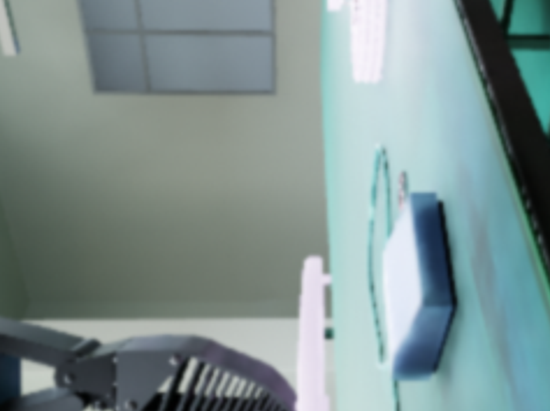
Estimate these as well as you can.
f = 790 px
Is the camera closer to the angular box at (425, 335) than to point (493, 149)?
No

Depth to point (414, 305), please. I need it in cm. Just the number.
41.0

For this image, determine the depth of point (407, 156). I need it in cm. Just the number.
60.0

